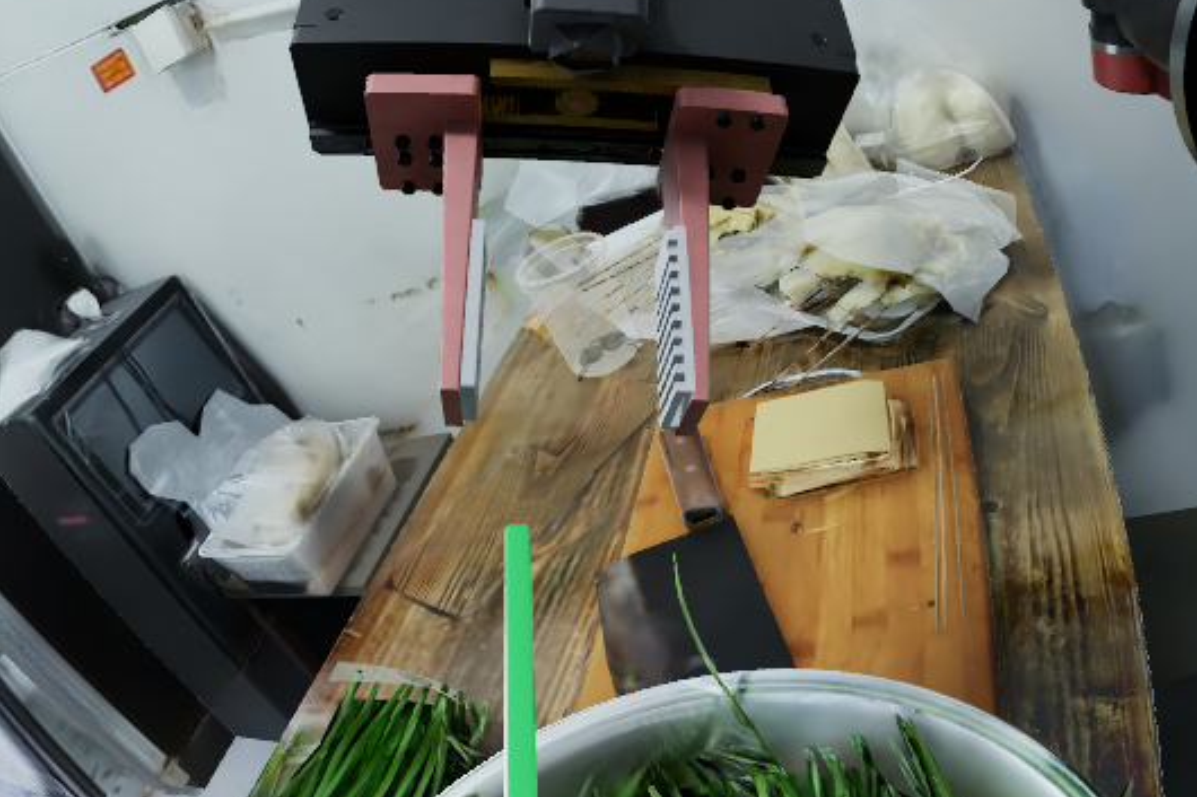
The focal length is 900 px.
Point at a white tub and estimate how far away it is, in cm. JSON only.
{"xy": [360, 466], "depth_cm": 143.7}
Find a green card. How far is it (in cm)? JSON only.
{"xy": [520, 536], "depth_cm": 14.8}
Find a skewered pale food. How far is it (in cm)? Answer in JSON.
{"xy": [870, 281], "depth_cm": 75.1}
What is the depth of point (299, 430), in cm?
148.3
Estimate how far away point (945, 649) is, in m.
0.454
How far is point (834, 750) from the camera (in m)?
0.372
